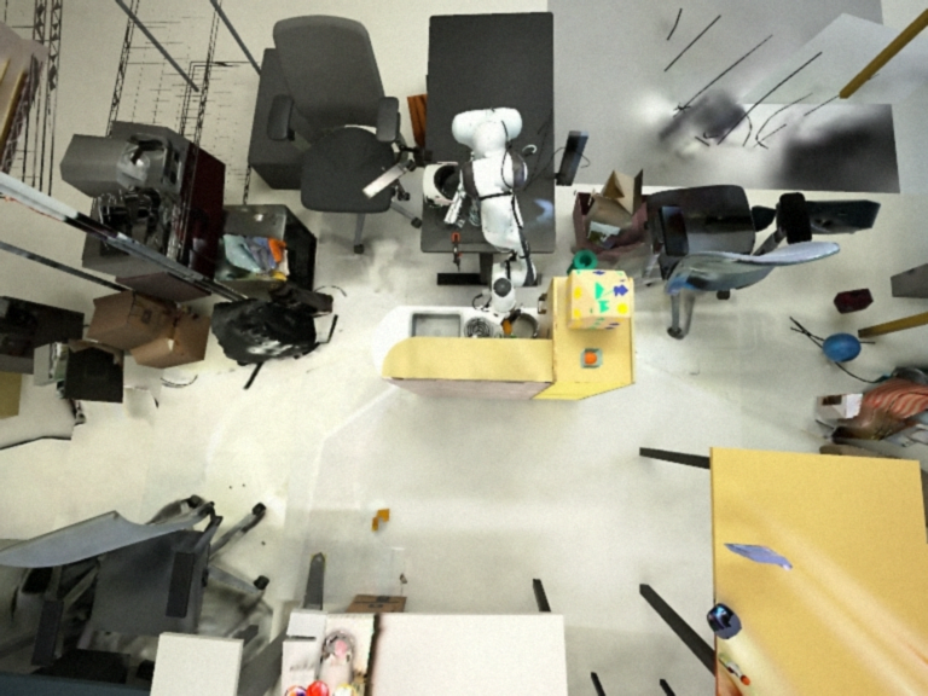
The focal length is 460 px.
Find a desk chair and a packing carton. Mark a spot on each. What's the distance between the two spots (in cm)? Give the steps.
Desk chair: pixel (148, 580), depth ≈ 205.6 cm
Packing carton: pixel (619, 198), depth ≈ 217.8 cm
Offset across the image ≈ 279.2 cm
Depth offset = 217.8 - 205.6 = 12.2 cm
Straight-line distance = √(offset across the image² + depth offset²) = √(279.2² + 12.2²) = 279.5 cm
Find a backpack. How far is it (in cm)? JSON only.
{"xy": [276, 335], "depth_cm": 242.3}
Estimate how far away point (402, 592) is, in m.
2.461
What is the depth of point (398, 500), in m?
2.543
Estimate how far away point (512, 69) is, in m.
2.162
